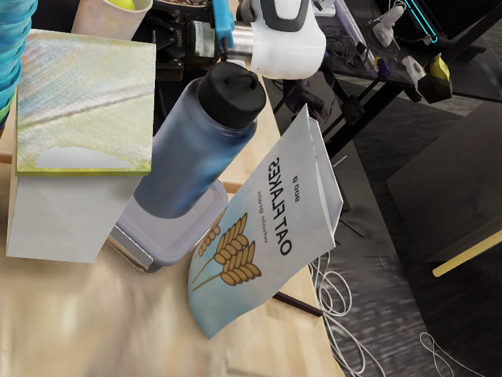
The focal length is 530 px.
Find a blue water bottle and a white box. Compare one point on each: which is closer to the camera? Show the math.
Blue water bottle: at (195, 144), depth: about 55.9 cm
White box: at (86, 139), depth: about 46.9 cm
Depths: 46.9 < 55.9
Closer to the camera: white box
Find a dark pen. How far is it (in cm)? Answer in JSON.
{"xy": [278, 296], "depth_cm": 75.4}
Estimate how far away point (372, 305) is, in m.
2.269
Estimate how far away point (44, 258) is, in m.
0.553
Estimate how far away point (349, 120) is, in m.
1.549
